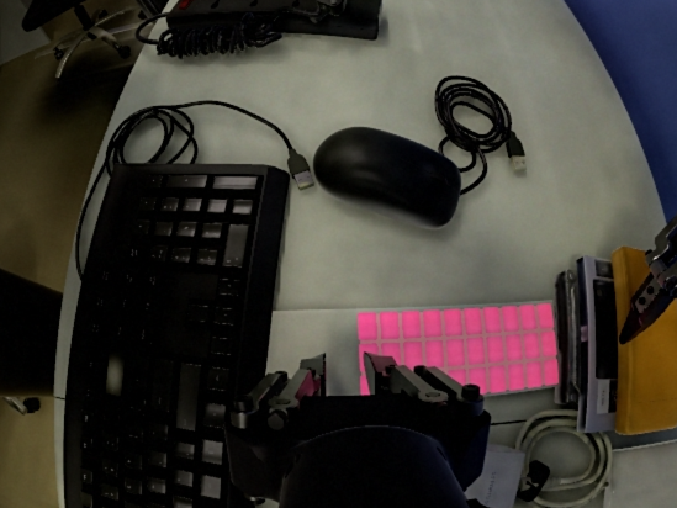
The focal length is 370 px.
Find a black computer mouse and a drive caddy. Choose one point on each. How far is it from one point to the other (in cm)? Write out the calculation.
Black computer mouse: pixel (395, 170), depth ≈ 23.6 cm
Drive caddy: pixel (591, 307), depth ≈ 21.7 cm
Offset across the image ≈ 17.1 cm
Depth offset = 23.6 - 21.7 = 1.9 cm
Total distance = √(offset across the image² + depth offset²) = √(17.1² + 1.9²) = 17.2 cm
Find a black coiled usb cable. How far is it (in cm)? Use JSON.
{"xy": [440, 104], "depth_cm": 28.3}
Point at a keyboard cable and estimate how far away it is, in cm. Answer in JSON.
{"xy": [299, 170], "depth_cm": 26.7}
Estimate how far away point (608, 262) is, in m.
0.23
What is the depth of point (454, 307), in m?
0.25
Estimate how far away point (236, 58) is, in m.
0.31
